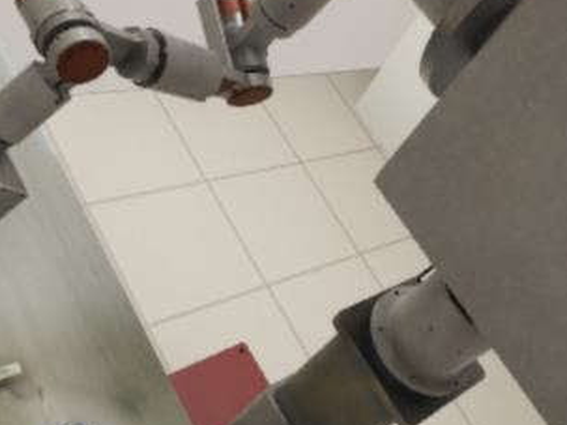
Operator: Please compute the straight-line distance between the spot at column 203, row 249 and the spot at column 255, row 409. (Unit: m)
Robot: 1.20 metres
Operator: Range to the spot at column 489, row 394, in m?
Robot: 2.20 metres
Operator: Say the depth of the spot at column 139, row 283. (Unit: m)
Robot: 1.88 metres
